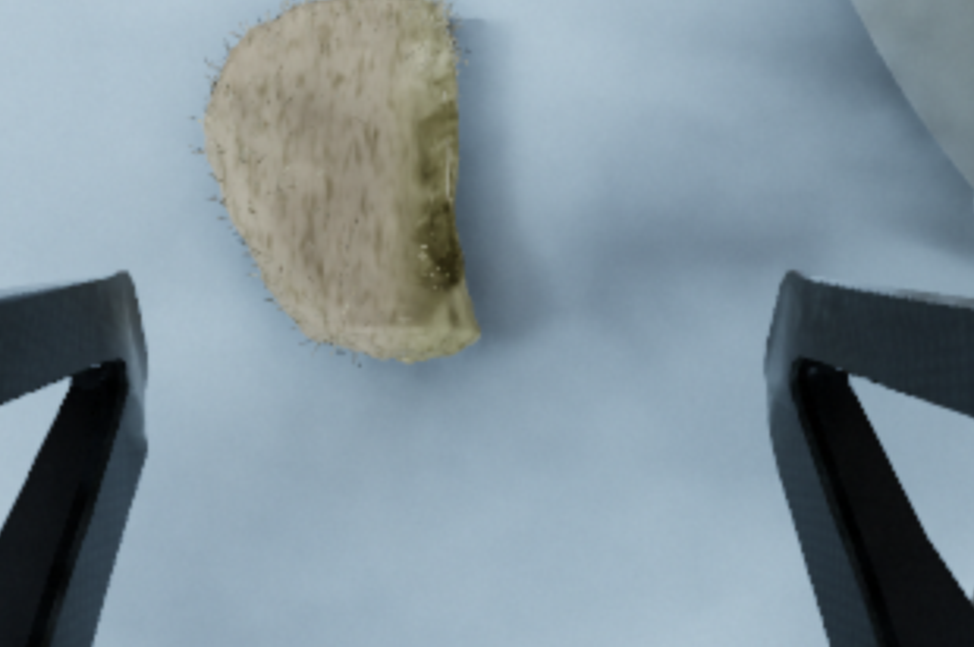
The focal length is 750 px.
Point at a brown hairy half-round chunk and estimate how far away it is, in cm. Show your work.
Location: (300, 171)
Edge pixels: (214, 178), (458, 165)
Apparent span = √((458 − 214)² + (178 − 165)²) = 244 px
Physical span ≈ 5.5 cm
Distance = focal length × physical span / apparent span = 750 × 5.5 / 244 = 16.9 cm
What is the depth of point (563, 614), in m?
0.164
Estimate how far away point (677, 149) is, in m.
0.191
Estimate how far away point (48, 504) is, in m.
0.068
